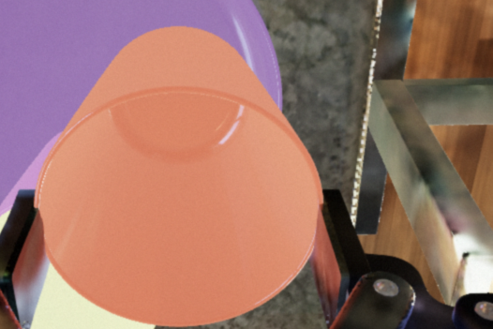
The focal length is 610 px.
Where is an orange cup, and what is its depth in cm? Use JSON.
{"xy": [232, 191], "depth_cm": 21.9}
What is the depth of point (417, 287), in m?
0.14
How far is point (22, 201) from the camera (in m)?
0.16
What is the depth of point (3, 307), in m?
0.12
